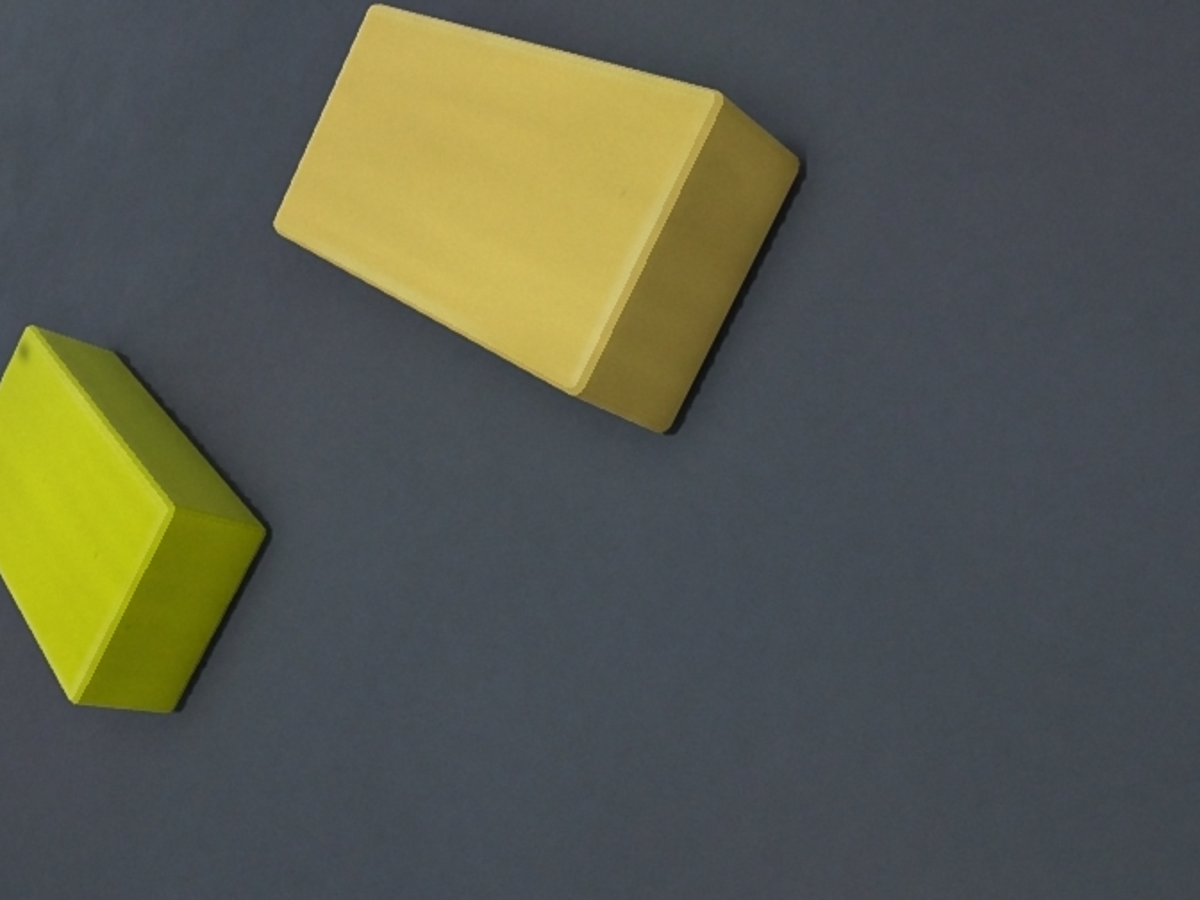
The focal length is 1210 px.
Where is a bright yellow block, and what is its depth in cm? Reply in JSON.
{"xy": [93, 563], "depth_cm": 16.0}
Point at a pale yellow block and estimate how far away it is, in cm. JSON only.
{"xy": [486, 211], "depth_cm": 12.4}
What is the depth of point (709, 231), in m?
0.113
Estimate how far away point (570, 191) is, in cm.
11.7
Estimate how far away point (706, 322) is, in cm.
11.8
